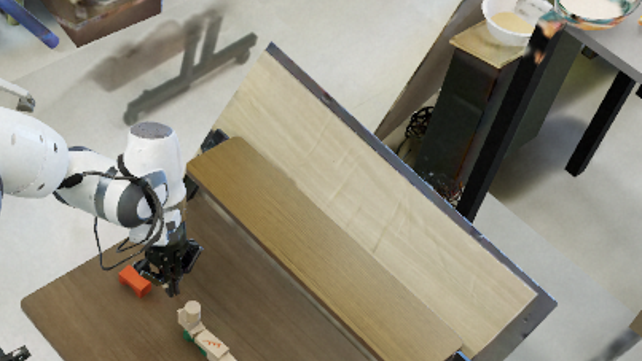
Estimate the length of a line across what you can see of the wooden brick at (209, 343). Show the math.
Real size ≈ 6.3 cm
Opposite edges: (199, 334), (224, 355)
Apparent size = √((224 − 199)² + (355 − 334)²) = 33 px
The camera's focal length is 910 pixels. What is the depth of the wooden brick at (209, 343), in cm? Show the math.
Depth = focal length × real size / apparent size = 910 × 6.3 / 33 = 173.7 cm
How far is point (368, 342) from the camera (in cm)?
160.6
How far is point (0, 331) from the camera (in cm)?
250.9
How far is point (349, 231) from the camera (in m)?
1.75
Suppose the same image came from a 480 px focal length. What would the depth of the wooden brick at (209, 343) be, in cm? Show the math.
Depth = focal length × real size / apparent size = 480 × 6.3 / 33 = 91.6 cm
